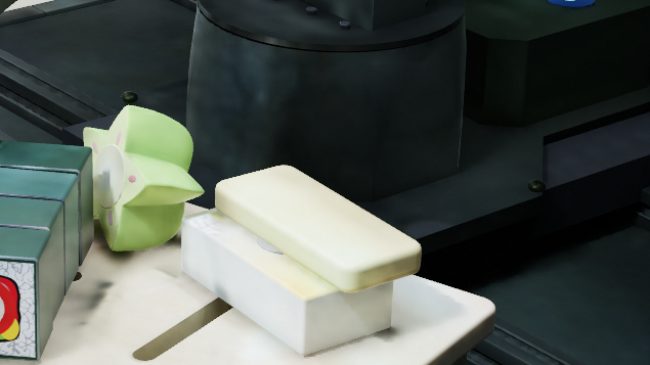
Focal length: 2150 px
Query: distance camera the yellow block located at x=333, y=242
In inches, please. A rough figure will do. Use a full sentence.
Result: Seen from the camera, the yellow block located at x=333, y=242 lies at a depth of 27 inches.
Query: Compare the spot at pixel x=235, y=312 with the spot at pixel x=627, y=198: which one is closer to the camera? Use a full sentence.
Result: Of the spot at pixel x=627, y=198 and the spot at pixel x=235, y=312, the one nearer the lens is the spot at pixel x=235, y=312.
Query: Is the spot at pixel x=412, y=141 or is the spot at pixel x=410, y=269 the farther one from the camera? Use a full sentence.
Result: In terms of distance to the camera, between the spot at pixel x=412, y=141 and the spot at pixel x=410, y=269 the larger belongs to the spot at pixel x=412, y=141.
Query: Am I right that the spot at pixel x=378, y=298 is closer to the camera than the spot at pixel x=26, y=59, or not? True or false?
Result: true
